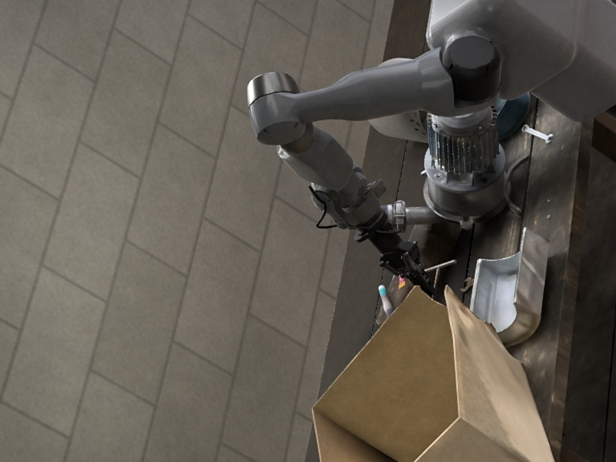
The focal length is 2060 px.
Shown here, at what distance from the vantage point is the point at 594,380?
4.706m

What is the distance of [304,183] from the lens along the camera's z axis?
571.6cm

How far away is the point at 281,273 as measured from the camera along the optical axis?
5.516 meters

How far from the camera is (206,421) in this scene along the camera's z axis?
513.6 cm

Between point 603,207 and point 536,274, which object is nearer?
point 536,274

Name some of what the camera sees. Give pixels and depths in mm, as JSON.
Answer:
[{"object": "curved silver metal trough", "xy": [516, 309], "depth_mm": 3820}]

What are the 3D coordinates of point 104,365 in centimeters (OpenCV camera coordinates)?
(-49.4, 32.7, 500.2)

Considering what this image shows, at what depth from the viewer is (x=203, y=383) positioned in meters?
5.180

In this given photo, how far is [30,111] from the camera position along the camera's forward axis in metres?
5.184

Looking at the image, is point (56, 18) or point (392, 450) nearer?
point (392, 450)

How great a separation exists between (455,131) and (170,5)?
184.4cm

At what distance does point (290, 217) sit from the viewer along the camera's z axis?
5.626 meters

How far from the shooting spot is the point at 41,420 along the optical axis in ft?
15.796

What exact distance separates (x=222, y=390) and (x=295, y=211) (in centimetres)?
65.7

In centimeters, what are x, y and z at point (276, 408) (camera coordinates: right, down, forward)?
(-8.2, 45.8, 530.4)

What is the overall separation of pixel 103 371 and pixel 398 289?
41.15 inches

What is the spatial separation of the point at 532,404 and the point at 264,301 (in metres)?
1.794

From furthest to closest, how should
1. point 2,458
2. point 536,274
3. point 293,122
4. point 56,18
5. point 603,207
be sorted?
point 56,18 > point 603,207 > point 2,458 > point 536,274 > point 293,122
